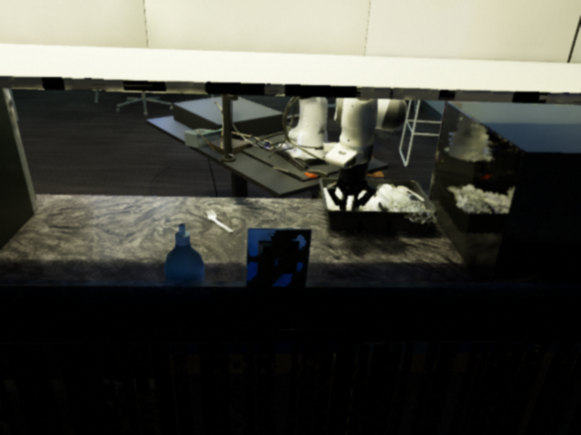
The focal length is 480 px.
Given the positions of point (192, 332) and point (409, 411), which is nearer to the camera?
point (192, 332)

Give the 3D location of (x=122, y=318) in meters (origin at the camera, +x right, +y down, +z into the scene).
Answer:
(-0.325, 0.195, 0.920)

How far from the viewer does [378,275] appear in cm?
114.0

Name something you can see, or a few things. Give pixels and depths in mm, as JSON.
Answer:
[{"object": "soap bottle", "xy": [176, 265], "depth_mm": 919}, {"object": "pale box", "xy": [196, 137], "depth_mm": 2098}, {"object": "black container", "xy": [391, 225], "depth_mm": 1319}, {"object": "white plastic utensils", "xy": [414, 206], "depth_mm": 1300}]

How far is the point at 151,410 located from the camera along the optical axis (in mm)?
1029

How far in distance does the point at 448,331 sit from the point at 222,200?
79.2 cm

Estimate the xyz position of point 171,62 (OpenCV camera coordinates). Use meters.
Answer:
(-0.219, -0.286, 0.876)

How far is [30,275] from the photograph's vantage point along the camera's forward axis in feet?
3.556

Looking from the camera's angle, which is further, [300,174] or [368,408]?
[300,174]

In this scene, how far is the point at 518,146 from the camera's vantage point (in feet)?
3.115

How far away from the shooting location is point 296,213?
4.673ft

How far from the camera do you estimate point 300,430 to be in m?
1.081

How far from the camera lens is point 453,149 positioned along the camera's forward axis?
1279 mm

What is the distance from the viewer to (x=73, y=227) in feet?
4.248

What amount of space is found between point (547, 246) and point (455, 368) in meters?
0.382

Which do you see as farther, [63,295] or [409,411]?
[409,411]

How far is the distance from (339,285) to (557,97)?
1.656 feet

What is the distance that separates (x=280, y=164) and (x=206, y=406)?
1103 millimetres
